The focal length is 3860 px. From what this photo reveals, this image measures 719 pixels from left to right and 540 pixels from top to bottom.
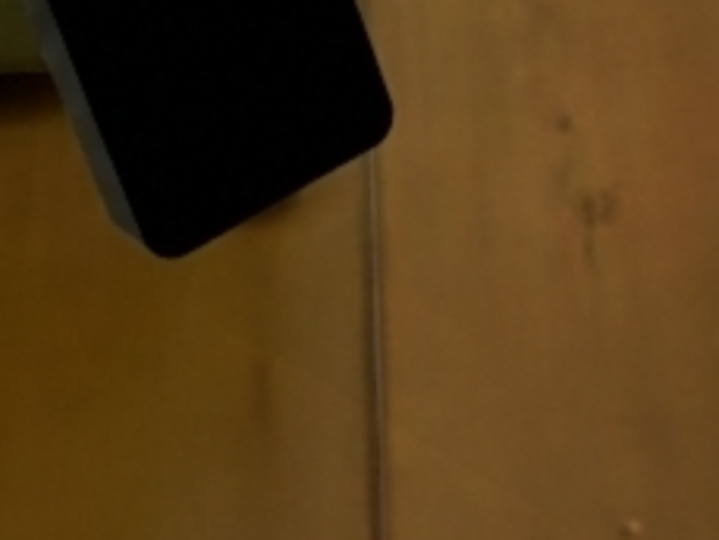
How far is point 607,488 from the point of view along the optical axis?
0.663 meters

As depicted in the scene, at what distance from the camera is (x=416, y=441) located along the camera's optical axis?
67.3 centimetres

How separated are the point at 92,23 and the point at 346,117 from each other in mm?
23

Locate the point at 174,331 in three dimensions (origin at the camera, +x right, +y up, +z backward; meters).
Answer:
(-0.033, -0.011, -0.696)

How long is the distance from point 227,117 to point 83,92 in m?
0.012

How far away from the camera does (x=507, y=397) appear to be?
2.234 ft

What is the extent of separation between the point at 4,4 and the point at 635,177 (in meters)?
0.123

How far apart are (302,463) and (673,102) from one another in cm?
11.9

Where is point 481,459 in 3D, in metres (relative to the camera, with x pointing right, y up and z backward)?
(0.021, -0.033, -0.669)

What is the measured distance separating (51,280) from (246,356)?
1.66 inches

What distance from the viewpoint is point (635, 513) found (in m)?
0.659

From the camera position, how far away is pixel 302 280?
705mm

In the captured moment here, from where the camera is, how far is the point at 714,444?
67.0 cm

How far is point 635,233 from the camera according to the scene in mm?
712

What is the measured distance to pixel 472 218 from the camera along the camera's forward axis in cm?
71.7

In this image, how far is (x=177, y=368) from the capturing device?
0.689 m

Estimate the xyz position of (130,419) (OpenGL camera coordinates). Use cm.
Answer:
(-4.0, -2.6, -67.9)
